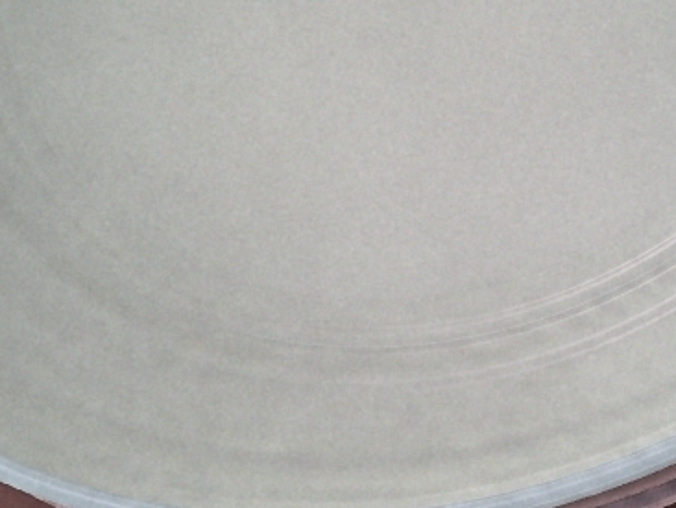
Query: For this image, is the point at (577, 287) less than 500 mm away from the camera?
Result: Yes
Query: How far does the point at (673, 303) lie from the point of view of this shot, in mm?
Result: 254 mm
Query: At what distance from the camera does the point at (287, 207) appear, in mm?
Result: 277 mm
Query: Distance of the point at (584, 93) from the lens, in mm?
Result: 272 mm
